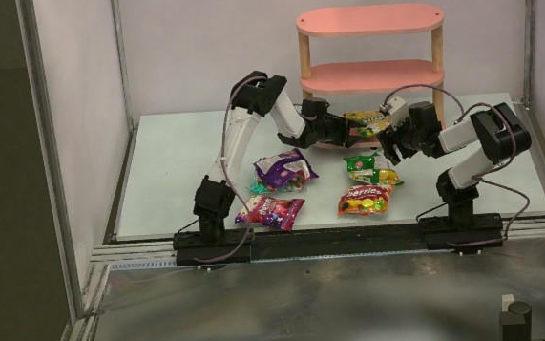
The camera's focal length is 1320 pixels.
Find the distance between the purple candy bag at [274, 174] and the camera.
It's 3.50 m away.
Find the distance between the green yellow candy bag at [374, 165] and the camera.
It's 3.54 m away.
Find the distance between the surface at [447, 225] and the camera.
It's 3.24 m away.
